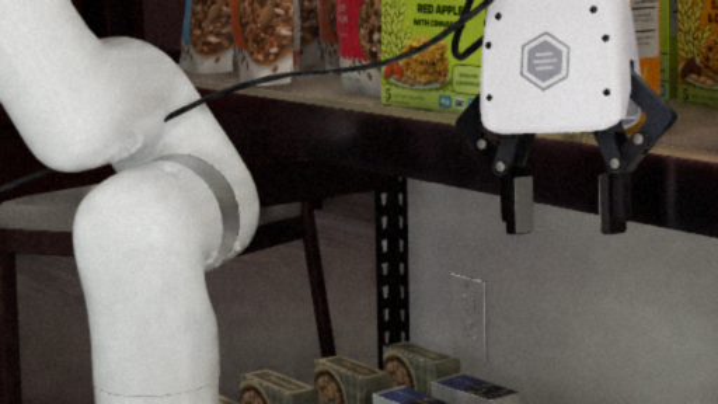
1. Estimate the camera's range to pixel x=161, y=277. Measure in m.
~1.21 m
2. Is pixel x=613, y=313 less than 4.6 m out from the lens? Reply YES or NO.
YES
3. What's the spatial distance between pixel x=234, y=37 and pixel x=192, y=162? Measure in m.
~0.70 m
4. Which of the two, pixel x=234, y=37 or pixel x=192, y=162, is further from the camera?
Pixel x=234, y=37
